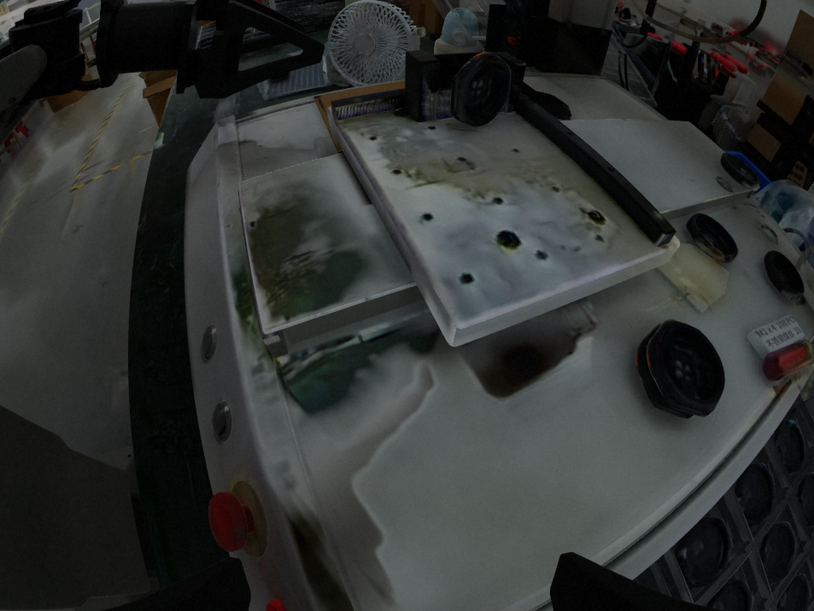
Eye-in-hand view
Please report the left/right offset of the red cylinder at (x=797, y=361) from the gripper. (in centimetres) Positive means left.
-26.6

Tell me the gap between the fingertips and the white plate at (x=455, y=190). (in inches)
6.8

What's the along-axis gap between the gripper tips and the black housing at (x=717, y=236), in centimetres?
17.6

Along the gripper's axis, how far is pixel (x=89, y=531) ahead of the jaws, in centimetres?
16.0

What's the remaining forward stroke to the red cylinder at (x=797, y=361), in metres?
0.085

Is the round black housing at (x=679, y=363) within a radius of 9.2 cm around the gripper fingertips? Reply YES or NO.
NO.

